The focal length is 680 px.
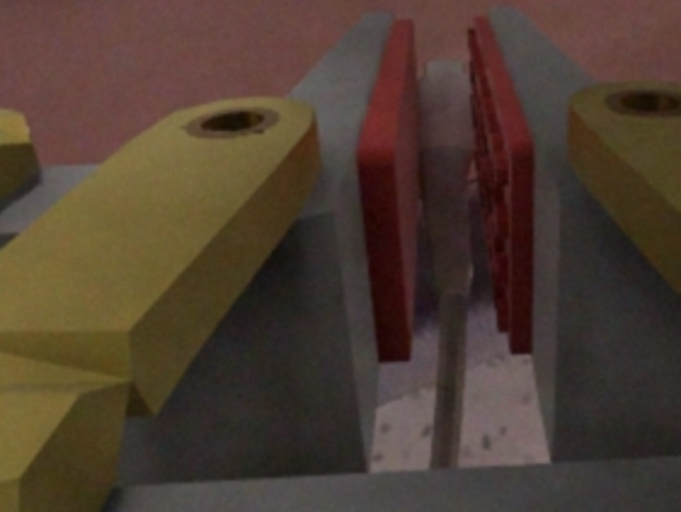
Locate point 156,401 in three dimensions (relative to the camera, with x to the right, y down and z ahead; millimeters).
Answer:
(-7, 5, 28)

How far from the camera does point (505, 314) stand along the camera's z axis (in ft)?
0.203

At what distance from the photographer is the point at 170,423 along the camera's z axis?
5.2cm

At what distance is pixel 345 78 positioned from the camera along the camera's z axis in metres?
0.070

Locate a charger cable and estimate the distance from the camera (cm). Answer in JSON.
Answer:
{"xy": [444, 394], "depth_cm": 8.5}

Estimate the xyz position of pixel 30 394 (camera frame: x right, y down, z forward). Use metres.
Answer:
(-0.009, 0.004, 0.024)

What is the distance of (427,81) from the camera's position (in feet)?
0.352

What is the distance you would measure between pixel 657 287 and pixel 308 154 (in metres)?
0.024

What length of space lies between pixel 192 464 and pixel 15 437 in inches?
1.32

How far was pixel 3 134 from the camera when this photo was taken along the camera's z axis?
50 millimetres

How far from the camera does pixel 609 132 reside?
0.037m

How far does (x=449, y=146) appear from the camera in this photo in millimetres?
95

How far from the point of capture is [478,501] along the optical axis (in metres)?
0.023
